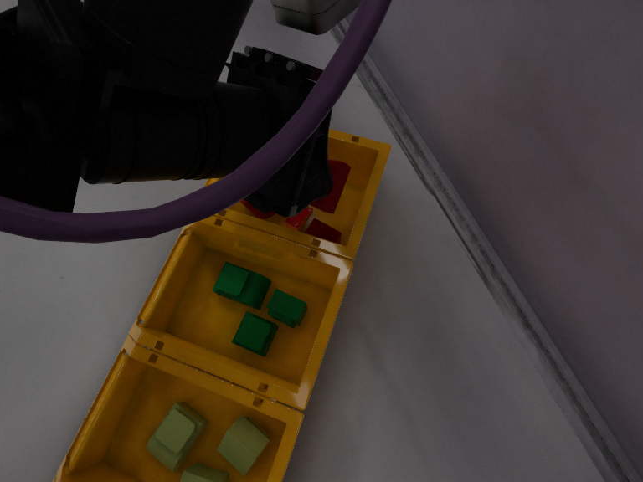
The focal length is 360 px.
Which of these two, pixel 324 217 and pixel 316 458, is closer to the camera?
pixel 316 458

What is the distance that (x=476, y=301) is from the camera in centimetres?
36.5

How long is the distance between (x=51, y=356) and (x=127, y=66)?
1.137ft

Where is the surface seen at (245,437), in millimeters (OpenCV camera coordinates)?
(-63, 161, 293)

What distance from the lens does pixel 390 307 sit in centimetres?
36.4

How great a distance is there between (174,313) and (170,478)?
14.5 cm

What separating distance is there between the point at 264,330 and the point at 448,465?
19.7 centimetres

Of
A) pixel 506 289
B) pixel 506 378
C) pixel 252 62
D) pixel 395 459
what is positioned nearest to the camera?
pixel 252 62

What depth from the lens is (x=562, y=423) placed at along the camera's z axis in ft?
1.072

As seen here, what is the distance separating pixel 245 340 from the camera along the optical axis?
0.328 m

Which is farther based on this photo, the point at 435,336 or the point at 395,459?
the point at 435,336

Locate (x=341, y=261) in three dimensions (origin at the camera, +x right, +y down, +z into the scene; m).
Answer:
(0.016, 0.017, 0.299)

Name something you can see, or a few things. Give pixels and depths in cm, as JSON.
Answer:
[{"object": "light green toy brick", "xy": [172, 443], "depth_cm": 29.9}]

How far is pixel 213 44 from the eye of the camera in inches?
5.45

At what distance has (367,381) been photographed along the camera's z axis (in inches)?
13.39

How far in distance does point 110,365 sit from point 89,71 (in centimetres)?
30.5

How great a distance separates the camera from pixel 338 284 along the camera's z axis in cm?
29.2

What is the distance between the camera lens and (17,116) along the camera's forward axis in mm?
120
